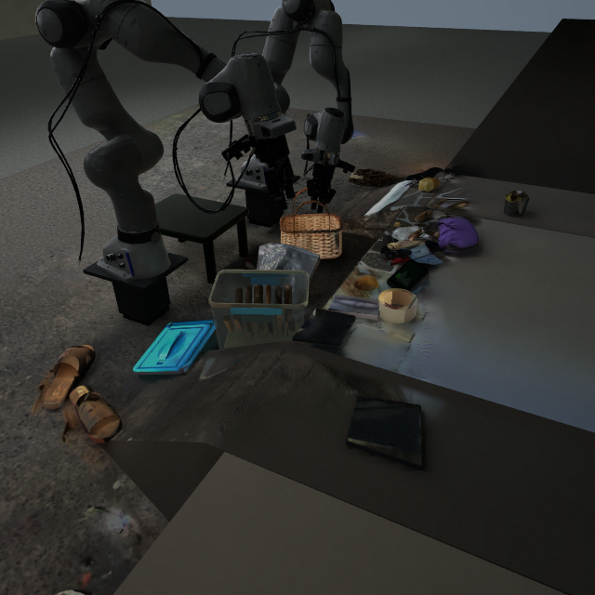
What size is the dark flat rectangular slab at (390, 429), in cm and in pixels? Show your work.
Physical span ≈ 14.1 cm
Endpoints: (351, 419), (421, 438)
Span in the image = sqrt((421 - 351)^2 + (438 - 419)^2) = 73 px
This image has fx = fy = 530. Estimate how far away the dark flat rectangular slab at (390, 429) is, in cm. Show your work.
Distance from the camera = focal length * physical span / span in the image = 530 * 14.1 / 73 = 102.4 cm
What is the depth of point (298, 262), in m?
1.710
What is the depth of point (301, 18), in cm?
173.9
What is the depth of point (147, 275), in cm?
152.9
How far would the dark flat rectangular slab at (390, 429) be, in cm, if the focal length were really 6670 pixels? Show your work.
Distance from the camera = focal length * physical span / span in the image = 6670 * 14.1 / 73 = 1288.3 cm
